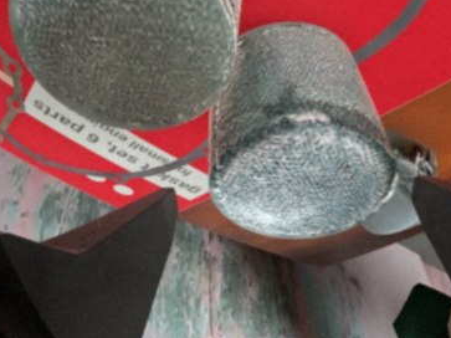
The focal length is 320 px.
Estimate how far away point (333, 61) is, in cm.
10.4
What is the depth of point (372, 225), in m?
0.184
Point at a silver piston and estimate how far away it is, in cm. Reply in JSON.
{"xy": [316, 147], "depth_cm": 8.4}
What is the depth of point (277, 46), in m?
0.107
